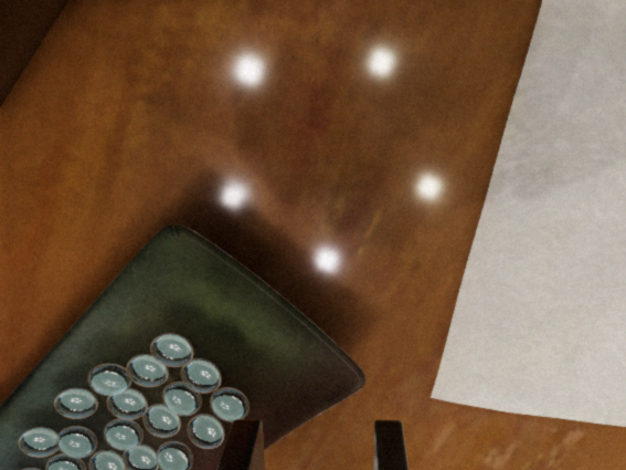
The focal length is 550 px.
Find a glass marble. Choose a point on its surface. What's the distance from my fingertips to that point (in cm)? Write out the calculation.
Where the fingertips would meet: at (317, 446), depth: about 14.7 cm
Glass marble: at (170, 346), depth: about 22.9 cm
Forward = object depth - fingertip depth = 22.9 - 14.7 = 8.2 cm
Right of the fingertips: about -6.6 cm
Down from the fingertips: about -1.5 cm
Total distance = sqrt(forward^2 + right^2 + down^2) = sqrt(8.2^2 + (-6.6)^2 + (-1.5)^2) = 10.6 cm
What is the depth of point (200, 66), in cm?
20.7
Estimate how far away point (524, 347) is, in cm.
26.2
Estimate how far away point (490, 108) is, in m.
0.217
